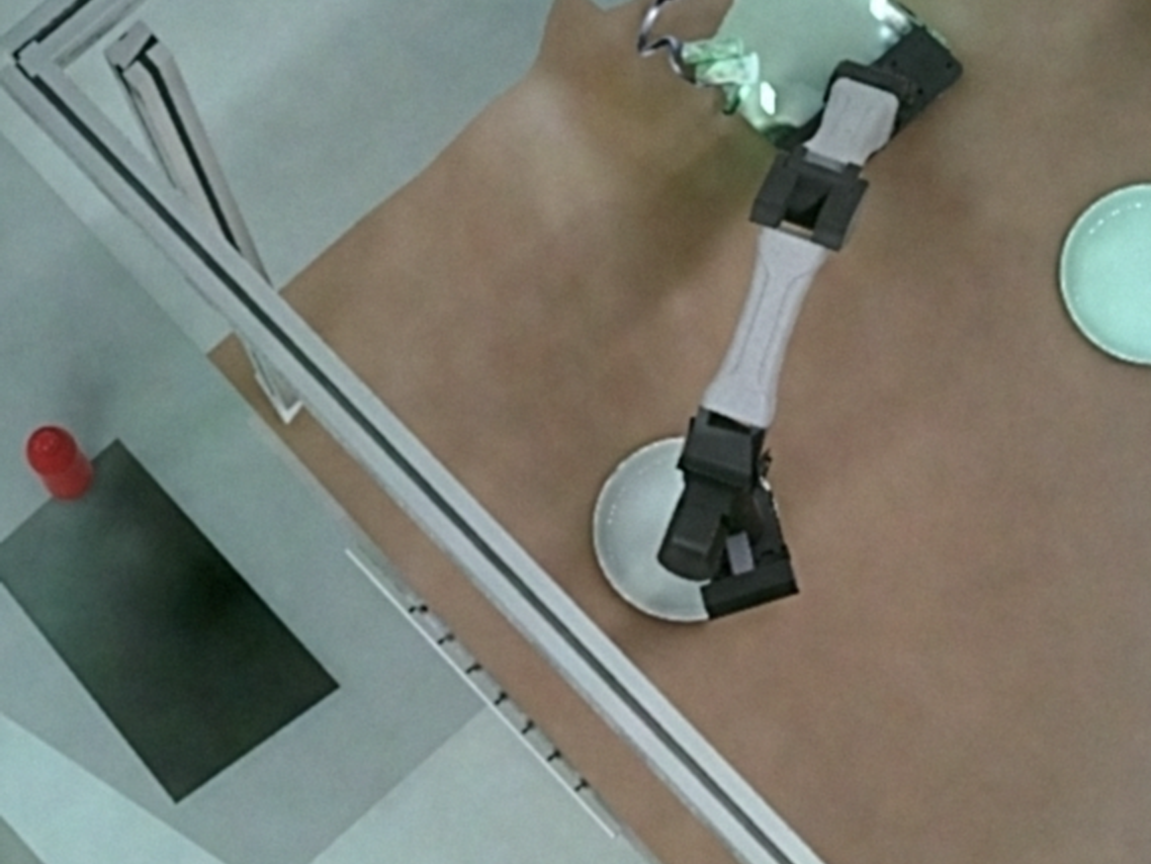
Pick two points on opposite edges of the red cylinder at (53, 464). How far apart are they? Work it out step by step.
Real size ≈ 6.0 cm
Opposite edges: (36, 477), (80, 447)
Apparent size = √((80 − 36)² + (477 − 447)²) = 53 px
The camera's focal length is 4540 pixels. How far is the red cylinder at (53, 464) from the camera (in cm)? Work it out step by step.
Depth = focal length × real size ÷ apparent size = 4540 × 6.0 ÷ 53 = 514.0 cm
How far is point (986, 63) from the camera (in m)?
4.639
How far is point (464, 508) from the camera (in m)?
3.365
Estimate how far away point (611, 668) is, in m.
3.340
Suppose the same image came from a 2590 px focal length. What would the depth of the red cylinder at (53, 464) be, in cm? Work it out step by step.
Depth = focal length × real size ÷ apparent size = 2590 × 6.0 ÷ 53 = 293.2 cm
